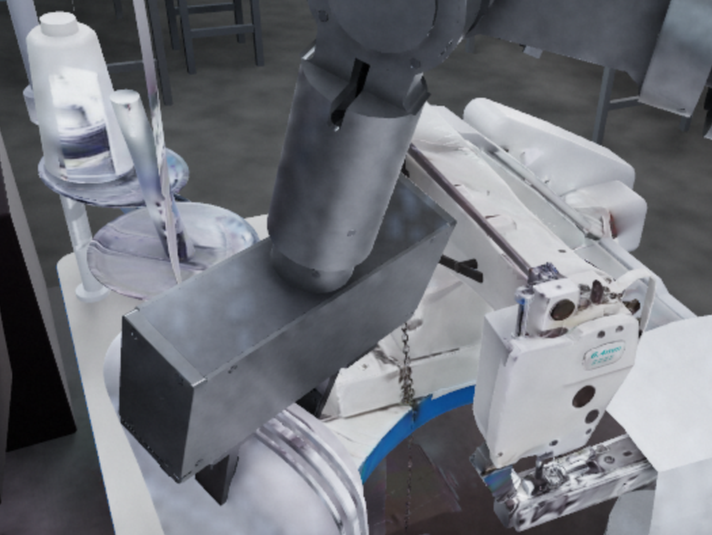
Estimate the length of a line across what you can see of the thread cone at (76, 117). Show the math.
True size ≈ 13.1 cm
Edge pixels: (48, 13), (94, 183)
Size in pixels = √((94 - 48)² + (183 - 13)²) = 176 px
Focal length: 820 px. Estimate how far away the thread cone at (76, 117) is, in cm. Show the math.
Depth = focal length · true size / size in pixels = 820 · 13.1 / 176 = 61.0 cm
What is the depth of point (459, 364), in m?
0.919
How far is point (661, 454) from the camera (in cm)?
80.5
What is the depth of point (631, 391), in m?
0.884
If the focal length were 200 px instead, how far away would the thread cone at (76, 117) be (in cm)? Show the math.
Depth = focal length · true size / size in pixels = 200 · 13.1 / 176 = 14.9 cm
